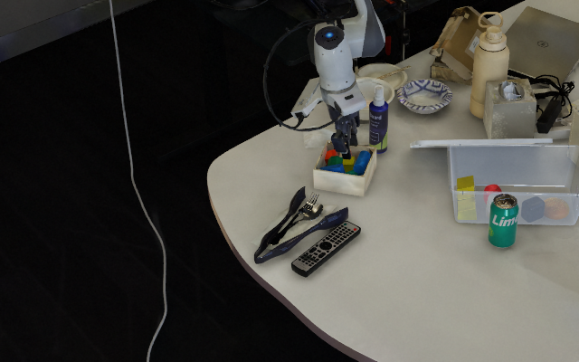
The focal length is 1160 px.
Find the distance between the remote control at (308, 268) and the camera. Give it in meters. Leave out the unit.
2.65
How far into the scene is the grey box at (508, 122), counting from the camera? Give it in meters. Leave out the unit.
2.99
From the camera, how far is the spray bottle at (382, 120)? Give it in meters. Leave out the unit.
2.95
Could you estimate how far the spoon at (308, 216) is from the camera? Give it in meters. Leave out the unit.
2.82
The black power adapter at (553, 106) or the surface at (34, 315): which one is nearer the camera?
black power adapter at (553, 106)
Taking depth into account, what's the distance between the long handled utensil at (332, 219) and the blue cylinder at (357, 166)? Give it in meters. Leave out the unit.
0.20
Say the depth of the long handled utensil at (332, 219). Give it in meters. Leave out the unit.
2.76
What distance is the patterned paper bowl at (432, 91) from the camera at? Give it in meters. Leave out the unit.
3.22
